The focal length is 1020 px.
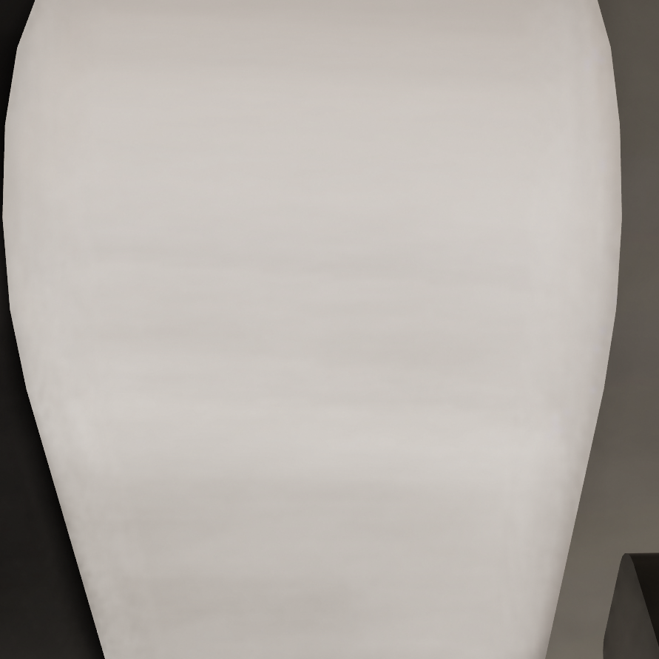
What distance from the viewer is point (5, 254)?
0.095 meters

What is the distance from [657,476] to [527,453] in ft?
0.496

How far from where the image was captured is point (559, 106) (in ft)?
0.281

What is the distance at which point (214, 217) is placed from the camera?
0.086m

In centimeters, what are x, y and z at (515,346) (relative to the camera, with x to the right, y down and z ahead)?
(1.6, 0.1, 8.8)

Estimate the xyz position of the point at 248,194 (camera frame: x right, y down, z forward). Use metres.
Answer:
(-0.007, -0.011, 0.086)

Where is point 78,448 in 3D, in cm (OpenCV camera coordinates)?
(-2.4, 1.1, 9.7)

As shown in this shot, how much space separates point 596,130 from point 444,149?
1.3cm

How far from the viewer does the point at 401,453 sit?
0.096m

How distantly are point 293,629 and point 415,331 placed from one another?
4.5 cm

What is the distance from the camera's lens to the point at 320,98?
0.284 ft

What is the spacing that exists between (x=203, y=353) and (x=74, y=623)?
1.98 inches

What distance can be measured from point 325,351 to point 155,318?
0.015 m

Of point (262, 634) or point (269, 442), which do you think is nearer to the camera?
point (269, 442)

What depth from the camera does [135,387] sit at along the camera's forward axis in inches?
3.60

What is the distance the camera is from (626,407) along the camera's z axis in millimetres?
219

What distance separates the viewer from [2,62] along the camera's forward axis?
3.97 inches

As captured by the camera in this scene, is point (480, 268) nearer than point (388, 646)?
Yes

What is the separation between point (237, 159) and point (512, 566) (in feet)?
0.170

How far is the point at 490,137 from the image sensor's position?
0.086 metres

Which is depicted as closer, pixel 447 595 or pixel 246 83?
pixel 246 83
